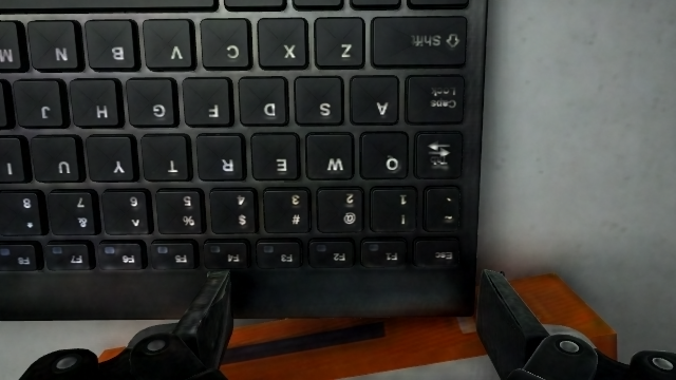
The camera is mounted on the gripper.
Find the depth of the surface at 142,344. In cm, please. 10.8
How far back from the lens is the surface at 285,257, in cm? 15.7
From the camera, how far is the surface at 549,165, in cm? 17.1
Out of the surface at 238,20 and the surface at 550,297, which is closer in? surface at 238,20
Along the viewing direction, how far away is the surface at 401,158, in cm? 15.1
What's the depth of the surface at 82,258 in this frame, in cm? 15.7
